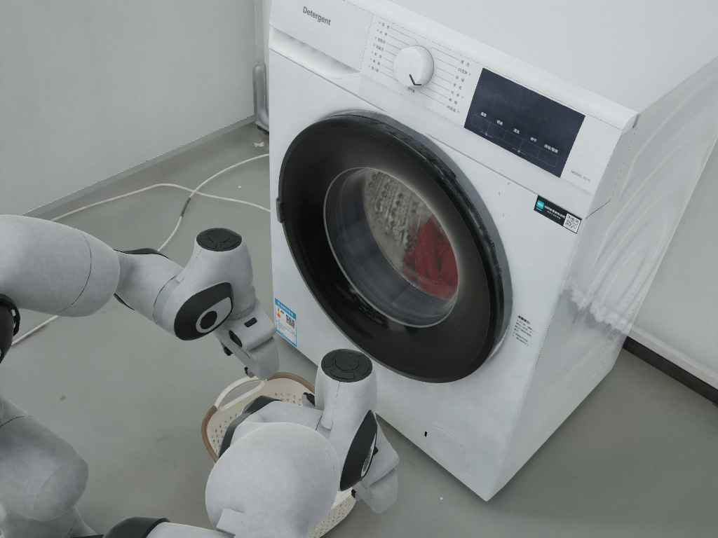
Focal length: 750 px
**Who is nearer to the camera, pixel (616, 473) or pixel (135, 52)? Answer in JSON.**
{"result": "pixel (616, 473)"}

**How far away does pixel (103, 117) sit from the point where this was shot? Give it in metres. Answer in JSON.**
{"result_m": 1.9}

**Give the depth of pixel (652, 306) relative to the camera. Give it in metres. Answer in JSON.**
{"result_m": 1.7}

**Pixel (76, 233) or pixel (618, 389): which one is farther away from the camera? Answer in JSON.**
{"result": "pixel (618, 389)"}

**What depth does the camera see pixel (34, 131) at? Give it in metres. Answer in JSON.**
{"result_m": 1.8}

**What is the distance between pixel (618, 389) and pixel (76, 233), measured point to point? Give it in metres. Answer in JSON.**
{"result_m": 1.2}

